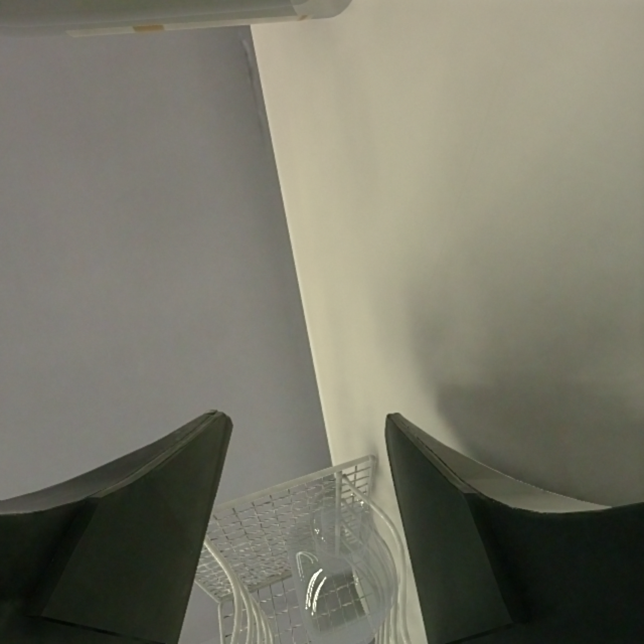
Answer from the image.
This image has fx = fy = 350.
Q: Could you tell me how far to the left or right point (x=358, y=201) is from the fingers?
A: 2.6 cm to the right
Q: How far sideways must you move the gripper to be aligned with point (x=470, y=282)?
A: 5.3 cm to the right
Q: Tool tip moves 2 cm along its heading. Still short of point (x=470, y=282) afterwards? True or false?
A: false
